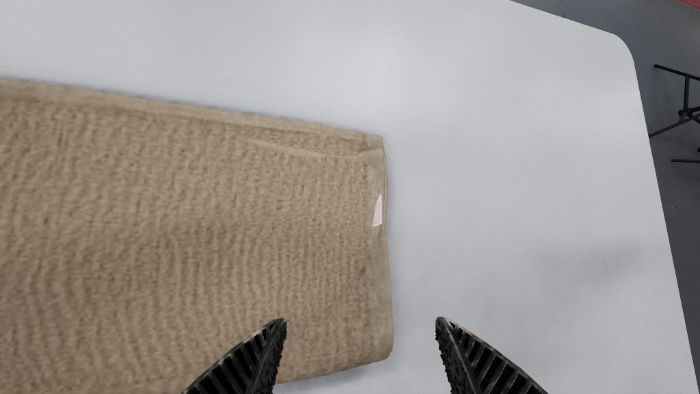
Point x=545, y=377 — depth?
1. 10.7 in
2. 6.4 in

1

Point x=446, y=57 — depth?
1. 11.4 in
2. 20.3 in

1

Point x=292, y=232 — depth?
1. 7.5 in
2. 13.5 in

1

Point x=230, y=338 — depth?
1. 6.7 in
2. 14.1 in

1

Point x=21, y=6 — depth?
1. 13.3 in
2. 7.0 in
3. 1.9 in
4. 3.7 in

2

Point x=9, y=269 — depth?
1. 10.0 in
2. 3.1 in
3. 1.7 in
4. 5.6 in

4

